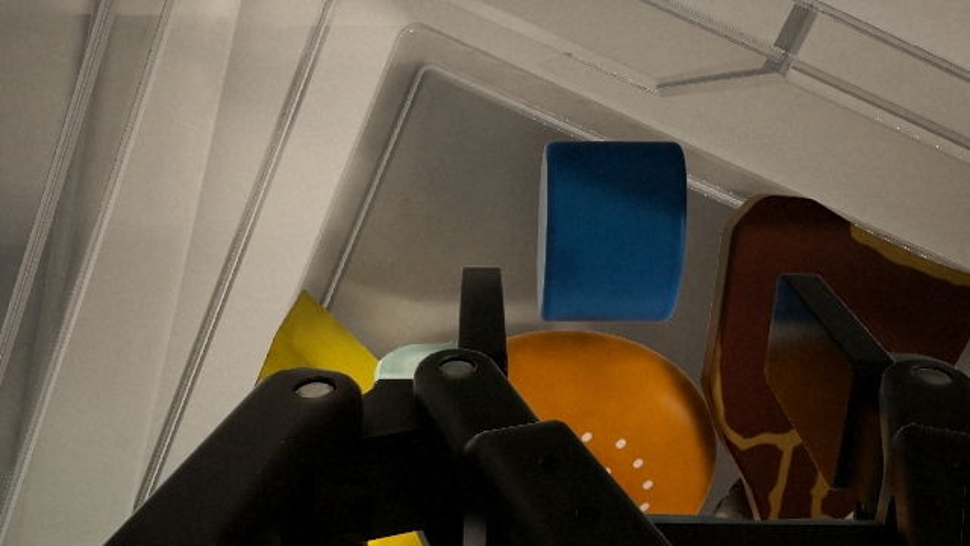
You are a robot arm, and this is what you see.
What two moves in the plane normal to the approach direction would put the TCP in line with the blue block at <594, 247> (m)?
Left: 0.005 m, up: 0.006 m
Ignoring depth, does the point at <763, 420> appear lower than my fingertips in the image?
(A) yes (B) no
A
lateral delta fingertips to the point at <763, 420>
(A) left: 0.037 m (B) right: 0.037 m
B
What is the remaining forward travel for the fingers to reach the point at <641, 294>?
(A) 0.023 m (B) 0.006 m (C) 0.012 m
A
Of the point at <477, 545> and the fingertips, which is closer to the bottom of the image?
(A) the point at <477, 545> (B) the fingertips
A
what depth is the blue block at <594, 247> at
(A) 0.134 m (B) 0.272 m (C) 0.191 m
C
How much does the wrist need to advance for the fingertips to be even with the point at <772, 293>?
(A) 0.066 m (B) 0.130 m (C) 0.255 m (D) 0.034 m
D
